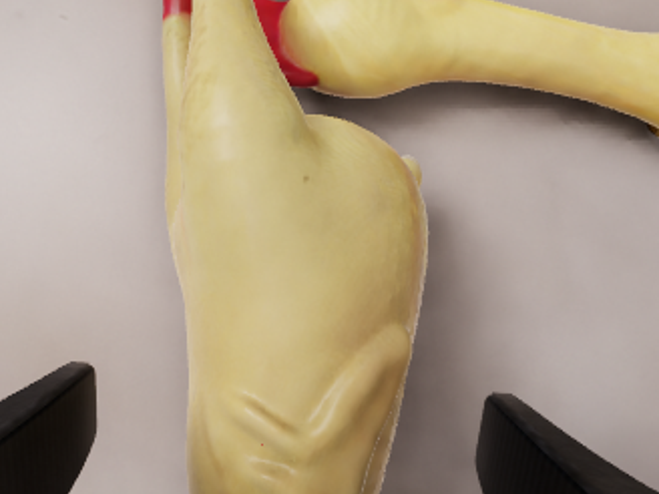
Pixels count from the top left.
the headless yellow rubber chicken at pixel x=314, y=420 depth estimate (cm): 11
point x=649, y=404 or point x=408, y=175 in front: point x=408, y=175
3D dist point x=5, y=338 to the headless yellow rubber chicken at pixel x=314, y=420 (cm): 13
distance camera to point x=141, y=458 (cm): 17
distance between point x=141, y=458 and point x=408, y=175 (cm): 13
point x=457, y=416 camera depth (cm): 18
